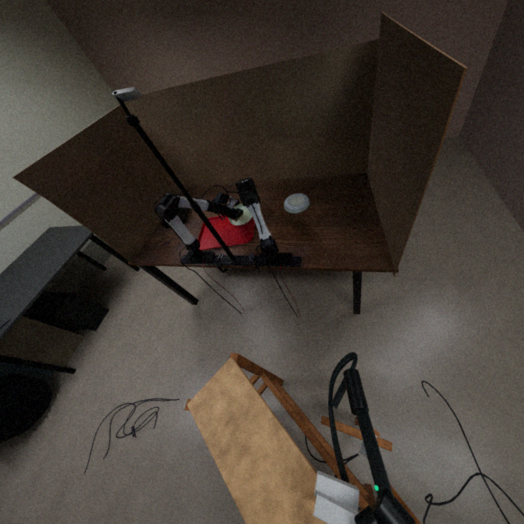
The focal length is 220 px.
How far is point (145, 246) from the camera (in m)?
1.638
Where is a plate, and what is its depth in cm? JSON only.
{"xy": [294, 205], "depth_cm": 152.6}
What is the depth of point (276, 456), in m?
0.707
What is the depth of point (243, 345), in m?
1.763
